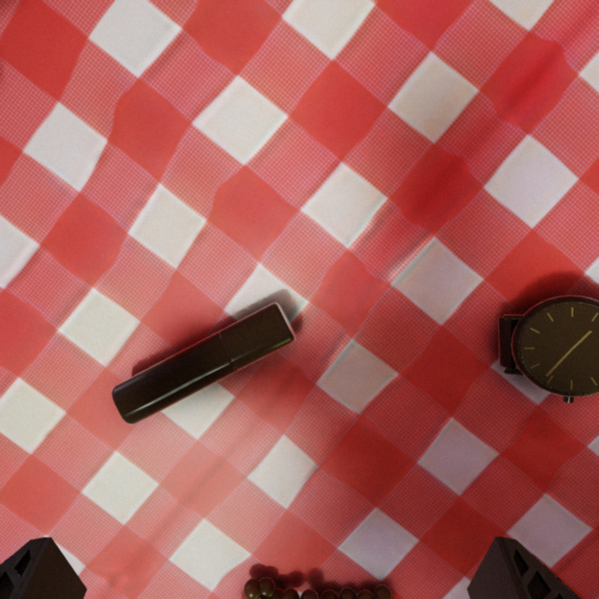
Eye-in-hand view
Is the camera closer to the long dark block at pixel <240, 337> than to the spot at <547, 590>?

no

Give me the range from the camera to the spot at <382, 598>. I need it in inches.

Somewhere near 6.8 in.

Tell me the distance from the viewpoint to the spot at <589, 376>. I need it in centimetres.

Its depth is about 14.3 cm.

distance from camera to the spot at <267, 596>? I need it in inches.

It's 6.7 in away.

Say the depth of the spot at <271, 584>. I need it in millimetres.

It's 173 mm away.

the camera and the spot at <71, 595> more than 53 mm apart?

yes

